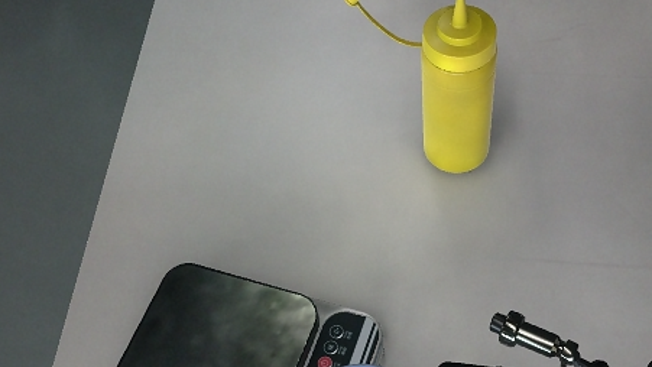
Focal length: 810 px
**What's the camera's distance to the yellow seasoning bottle seen at column 456, row 97? Use cm. Say it as you would aloud.**
Sixty-eight centimetres.

**Of point column 421, row 278 and point column 340, row 85, which is a longer way from the camera?**
Point column 340, row 85.

**Find the distance between point column 36, row 309 and the camera. Use cm. Say it as you would aloud.**
One hundred sixty-one centimetres.

**Estimate how far from the lens point column 412, row 146 is. Use cm. Say it as you would aloud.**
Eighty-one centimetres.

**what depth is point column 221, row 132 at
Use cm. Say it as you would aloud.**
Eighty-four centimetres.

